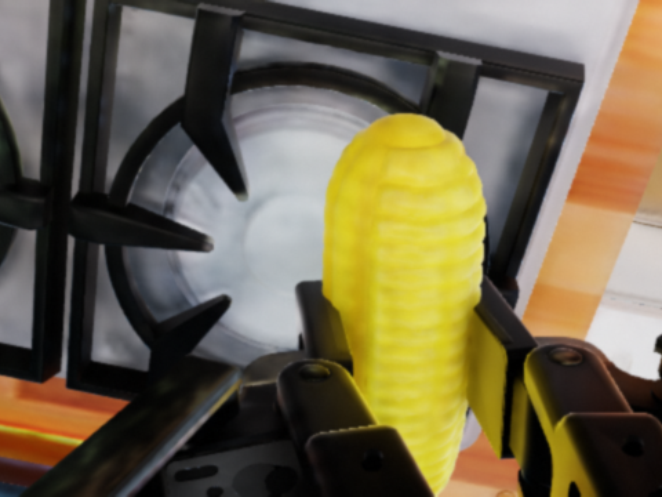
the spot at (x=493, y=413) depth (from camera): 14.4 cm.
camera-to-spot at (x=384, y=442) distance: 9.8 cm.
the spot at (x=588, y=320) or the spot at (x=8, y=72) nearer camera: The spot at (x=8, y=72).
